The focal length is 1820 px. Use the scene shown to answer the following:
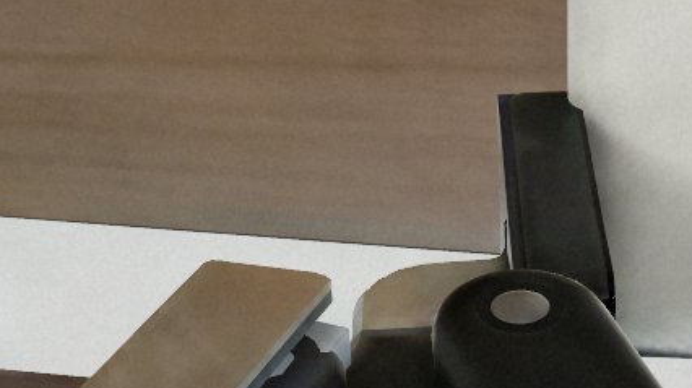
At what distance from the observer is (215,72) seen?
0.448 meters

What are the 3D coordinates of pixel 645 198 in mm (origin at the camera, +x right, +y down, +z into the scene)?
(26, 0, 158)

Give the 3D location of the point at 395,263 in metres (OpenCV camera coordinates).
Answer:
(0.038, 0.054, 1.396)

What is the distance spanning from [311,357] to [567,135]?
4.4cm

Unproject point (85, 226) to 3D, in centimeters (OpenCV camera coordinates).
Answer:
(-20.5, 2.6, 145.1)

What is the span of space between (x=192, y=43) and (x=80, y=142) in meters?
0.047

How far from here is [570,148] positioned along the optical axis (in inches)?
5.95

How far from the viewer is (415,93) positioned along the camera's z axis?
43.7 centimetres

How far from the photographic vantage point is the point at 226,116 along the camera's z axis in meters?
0.456

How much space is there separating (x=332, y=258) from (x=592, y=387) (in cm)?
129.6

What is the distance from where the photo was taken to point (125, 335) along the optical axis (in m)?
1.511

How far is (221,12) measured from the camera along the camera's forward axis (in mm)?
438

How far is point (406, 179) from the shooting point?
1.487ft

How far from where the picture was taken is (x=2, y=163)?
0.483 m

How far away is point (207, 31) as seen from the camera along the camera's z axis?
442mm

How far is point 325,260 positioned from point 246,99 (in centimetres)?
96.3
